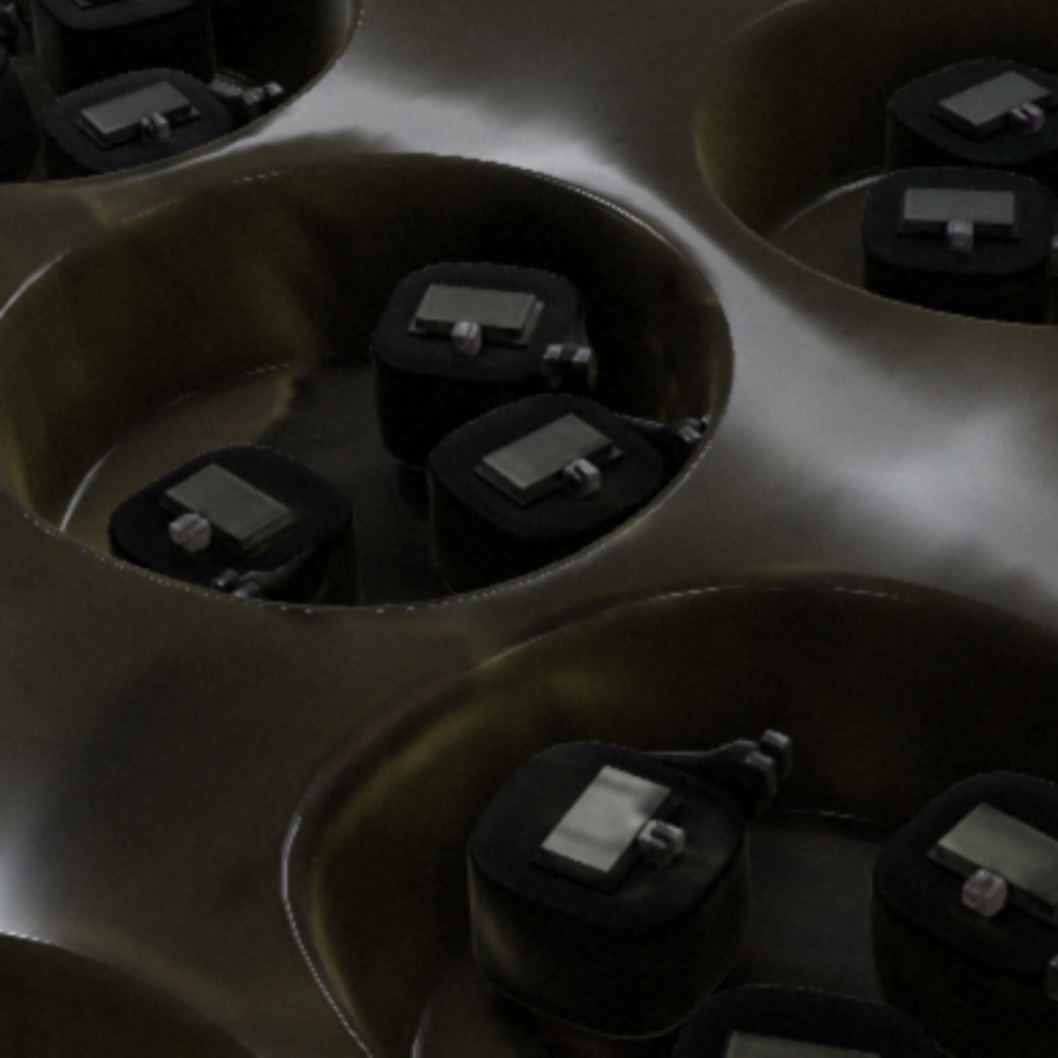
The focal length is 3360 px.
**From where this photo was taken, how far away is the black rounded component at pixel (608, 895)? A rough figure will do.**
0.38 metres.

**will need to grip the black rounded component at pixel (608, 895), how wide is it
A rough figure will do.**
0.03 metres.

